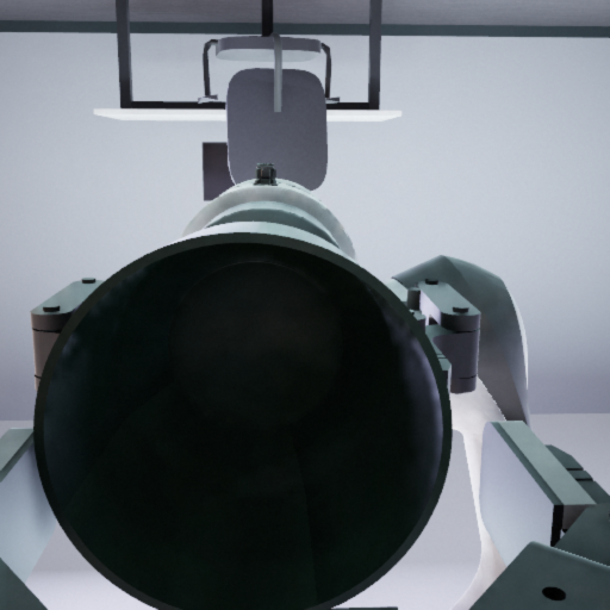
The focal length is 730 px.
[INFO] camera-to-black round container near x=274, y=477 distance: 7.5 inches
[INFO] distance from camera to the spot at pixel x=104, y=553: 5.5 inches
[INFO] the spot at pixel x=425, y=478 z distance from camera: 5.6 inches
